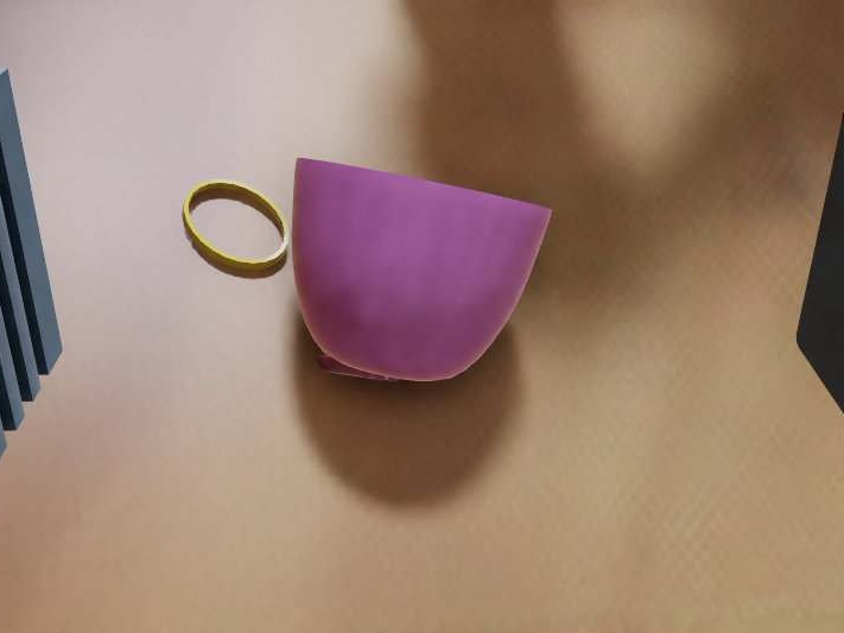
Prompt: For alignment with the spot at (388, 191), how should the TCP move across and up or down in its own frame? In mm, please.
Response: left by 3 mm; down by 16 mm

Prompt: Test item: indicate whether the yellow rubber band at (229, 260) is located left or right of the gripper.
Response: left

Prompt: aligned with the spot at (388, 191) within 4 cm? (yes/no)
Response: yes

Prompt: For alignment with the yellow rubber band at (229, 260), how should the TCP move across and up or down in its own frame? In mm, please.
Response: left by 28 mm; down by 37 mm

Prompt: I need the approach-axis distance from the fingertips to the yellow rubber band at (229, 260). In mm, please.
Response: around 70 mm

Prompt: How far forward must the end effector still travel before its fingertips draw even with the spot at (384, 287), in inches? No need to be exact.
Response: around 2 in

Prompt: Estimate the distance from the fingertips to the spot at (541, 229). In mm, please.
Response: around 64 mm

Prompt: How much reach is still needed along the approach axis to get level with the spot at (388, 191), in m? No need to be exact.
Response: around 0.05 m

